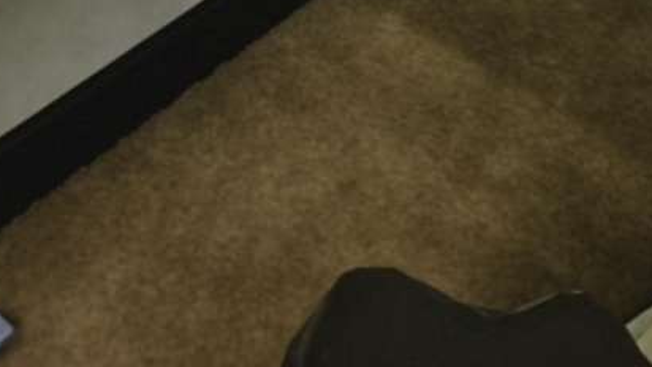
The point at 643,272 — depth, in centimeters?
39.2 cm
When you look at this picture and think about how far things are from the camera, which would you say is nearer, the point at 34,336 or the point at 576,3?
The point at 34,336
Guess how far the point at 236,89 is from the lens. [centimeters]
50.0 cm
